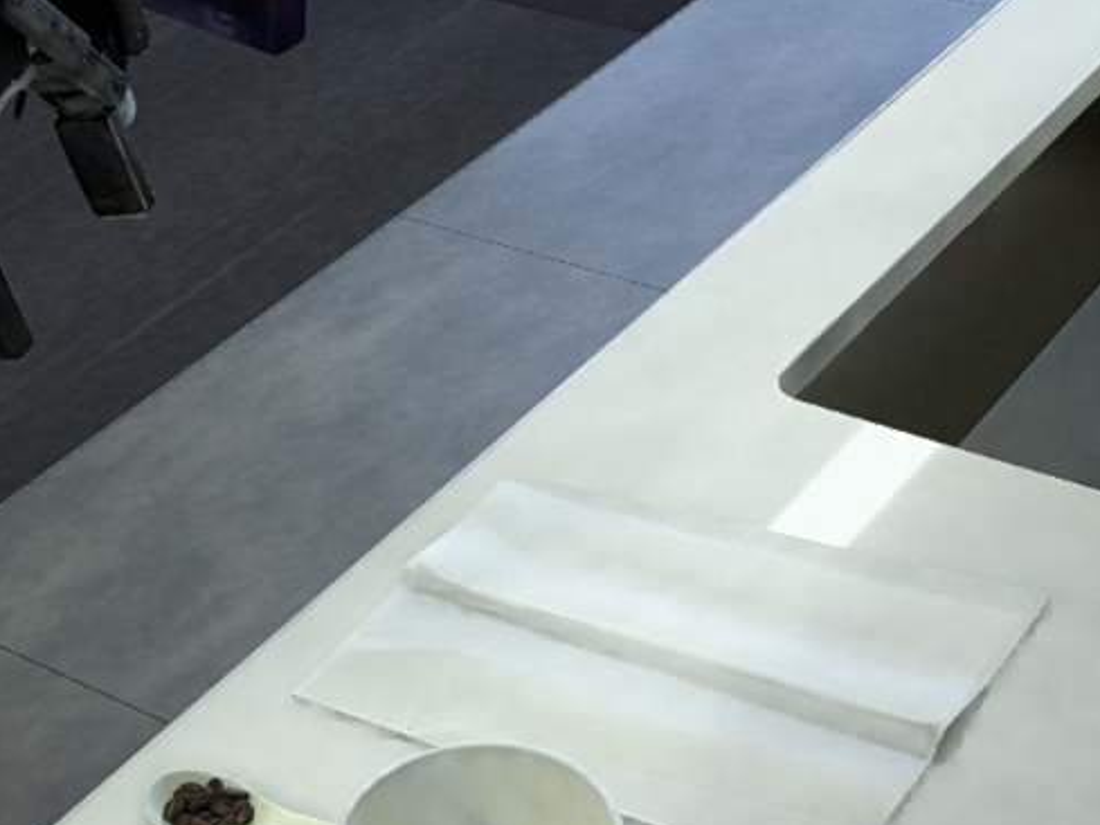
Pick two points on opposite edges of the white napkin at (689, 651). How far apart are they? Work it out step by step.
Real span ≈ 23.7 cm
Edge pixels: (418, 553), (939, 742)
Span in pixels = √((939 − 418)² + (742 − 553)²) = 554 px
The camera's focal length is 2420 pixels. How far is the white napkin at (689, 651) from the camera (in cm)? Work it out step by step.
Distance = focal length × real span / span in pixels = 2420 × 23.7 / 554 = 103.5 cm
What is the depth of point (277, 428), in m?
2.716
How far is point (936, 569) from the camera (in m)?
1.010
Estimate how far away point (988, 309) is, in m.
1.358
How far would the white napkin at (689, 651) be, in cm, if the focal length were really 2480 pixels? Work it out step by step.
Distance = focal length × real span / span in pixels = 2480 × 23.7 / 554 = 106.1 cm
